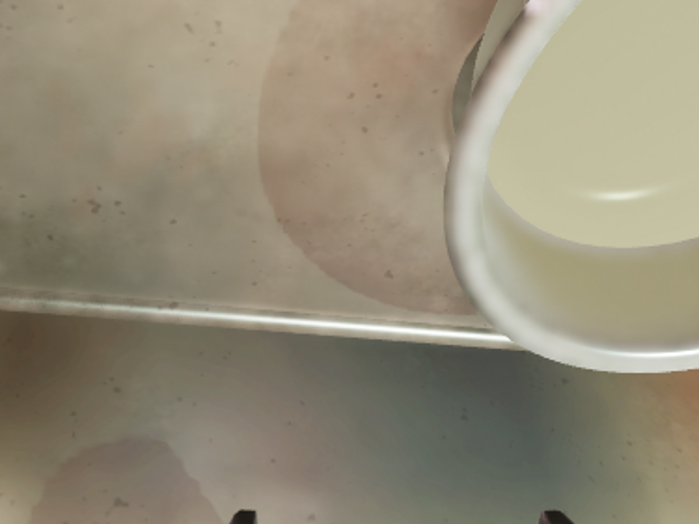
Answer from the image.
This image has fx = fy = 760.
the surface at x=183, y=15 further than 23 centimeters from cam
Yep
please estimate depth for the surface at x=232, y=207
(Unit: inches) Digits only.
15.3
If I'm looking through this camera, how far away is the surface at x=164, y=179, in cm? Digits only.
36.9
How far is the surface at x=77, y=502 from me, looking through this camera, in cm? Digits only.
33.9
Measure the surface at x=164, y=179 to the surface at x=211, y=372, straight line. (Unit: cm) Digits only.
10.8
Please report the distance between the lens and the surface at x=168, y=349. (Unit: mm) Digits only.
411
